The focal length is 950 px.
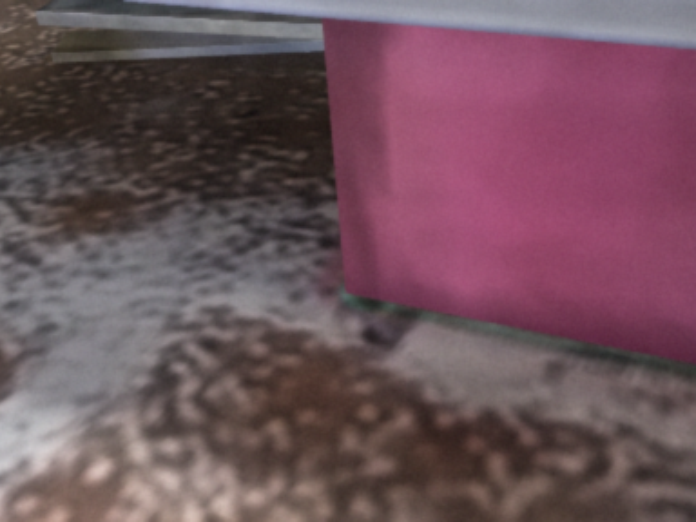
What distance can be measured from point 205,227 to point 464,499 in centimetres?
8.2

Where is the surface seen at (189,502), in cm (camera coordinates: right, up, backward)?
(-2.1, -3.2, -12.4)

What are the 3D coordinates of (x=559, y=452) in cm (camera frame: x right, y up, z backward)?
(2.8, -2.6, -12.8)

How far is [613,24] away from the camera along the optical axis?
0.216 ft

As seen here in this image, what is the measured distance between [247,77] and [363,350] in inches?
4.57

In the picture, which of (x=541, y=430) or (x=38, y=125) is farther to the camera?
(x=38, y=125)

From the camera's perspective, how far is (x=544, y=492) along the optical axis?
12.2 cm

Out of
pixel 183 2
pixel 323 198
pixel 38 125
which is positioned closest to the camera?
pixel 183 2

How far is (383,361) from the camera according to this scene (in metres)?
0.15

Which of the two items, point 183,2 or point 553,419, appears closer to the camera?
point 183,2

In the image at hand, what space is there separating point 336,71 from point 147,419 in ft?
0.19

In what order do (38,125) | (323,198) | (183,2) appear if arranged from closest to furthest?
(183,2)
(323,198)
(38,125)

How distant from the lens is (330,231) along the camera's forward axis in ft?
0.58

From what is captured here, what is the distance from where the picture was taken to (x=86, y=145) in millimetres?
216

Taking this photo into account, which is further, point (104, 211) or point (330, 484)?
point (104, 211)

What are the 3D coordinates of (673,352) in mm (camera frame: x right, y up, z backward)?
(47, -13, -140)

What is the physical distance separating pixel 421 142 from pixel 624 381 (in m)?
0.04

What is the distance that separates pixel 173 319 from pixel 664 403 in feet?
0.26

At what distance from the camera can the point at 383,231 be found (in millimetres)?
150

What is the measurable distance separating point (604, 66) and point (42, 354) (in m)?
0.10

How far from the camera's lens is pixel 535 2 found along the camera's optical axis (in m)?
0.07

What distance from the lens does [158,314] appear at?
0.16 meters

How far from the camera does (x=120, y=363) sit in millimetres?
150
